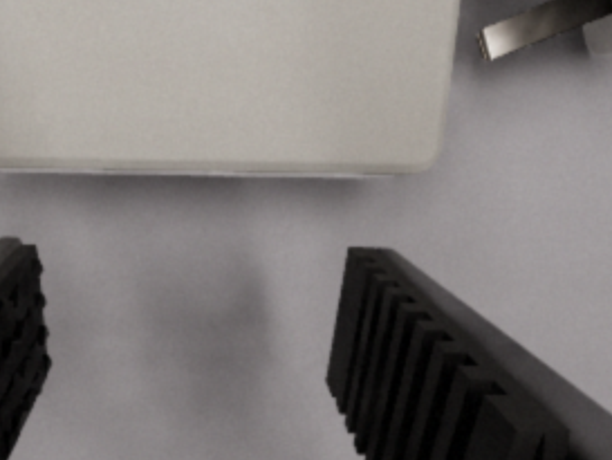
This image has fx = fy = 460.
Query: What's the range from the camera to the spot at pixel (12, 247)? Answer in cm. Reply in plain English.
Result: The estimated depth of the spot at pixel (12, 247) from the camera is 5.6 cm.
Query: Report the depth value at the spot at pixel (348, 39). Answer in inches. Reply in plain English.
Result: The spot at pixel (348, 39) lies at roughly 3.1 in from the camera.
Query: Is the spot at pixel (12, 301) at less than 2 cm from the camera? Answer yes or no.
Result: No.
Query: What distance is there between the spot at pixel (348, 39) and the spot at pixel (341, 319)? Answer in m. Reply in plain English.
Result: In the real scene, the spot at pixel (348, 39) and the spot at pixel (341, 319) are separated by 0.045 m, point to point.
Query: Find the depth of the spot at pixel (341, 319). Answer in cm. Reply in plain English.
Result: In this image, the depth of the spot at pixel (341, 319) is roughly 7.2 cm.
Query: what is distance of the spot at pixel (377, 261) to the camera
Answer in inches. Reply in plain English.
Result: The camera is separated from the spot at pixel (377, 261) by 2.6 in.
